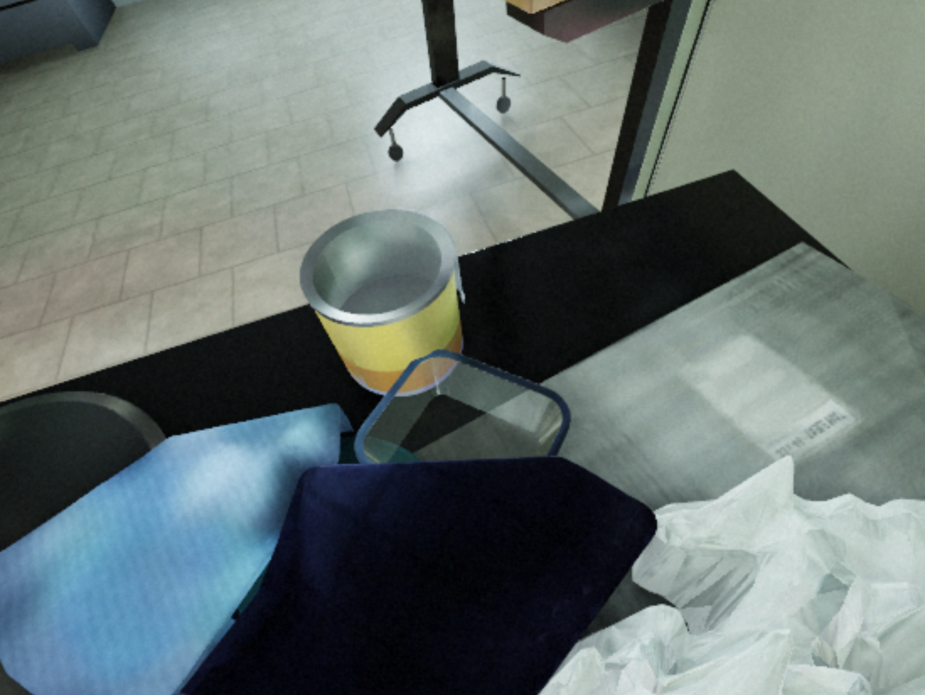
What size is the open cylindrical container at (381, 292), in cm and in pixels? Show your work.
True span ≈ 7.6 cm
Opposite edges: (325, 329), (463, 252)
Apparent span = √((463 - 325)² + (329 - 252)²) = 158 px
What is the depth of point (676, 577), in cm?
15.8
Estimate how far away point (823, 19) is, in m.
0.316
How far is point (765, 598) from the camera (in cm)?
12.8
